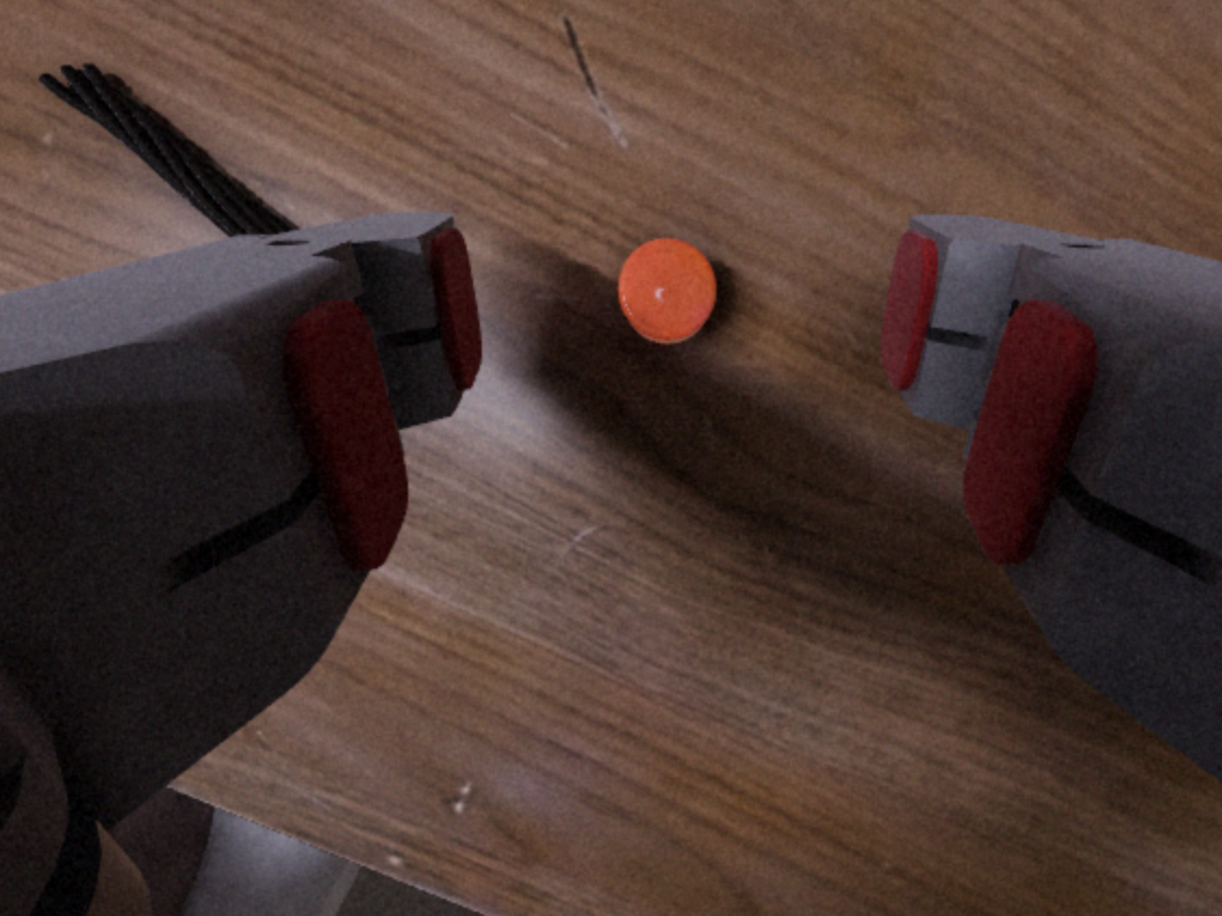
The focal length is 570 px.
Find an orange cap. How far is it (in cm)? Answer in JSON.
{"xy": [678, 302], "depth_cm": 15.4}
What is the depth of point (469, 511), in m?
0.188
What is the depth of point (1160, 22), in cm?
16.7
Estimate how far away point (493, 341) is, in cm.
17.9
